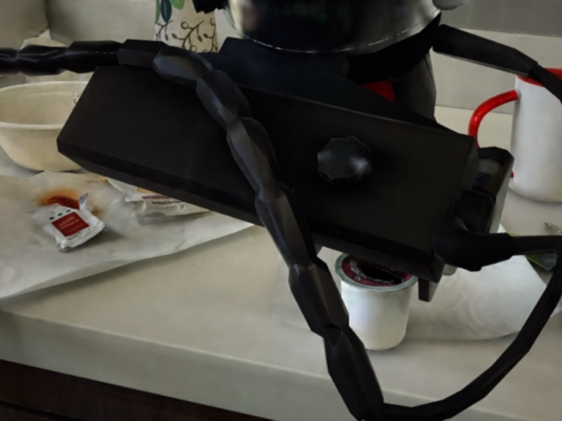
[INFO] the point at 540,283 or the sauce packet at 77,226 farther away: The sauce packet at 77,226
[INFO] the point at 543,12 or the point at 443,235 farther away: The point at 543,12
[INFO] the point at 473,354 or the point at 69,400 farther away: The point at 69,400
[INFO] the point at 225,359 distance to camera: 36.0 cm
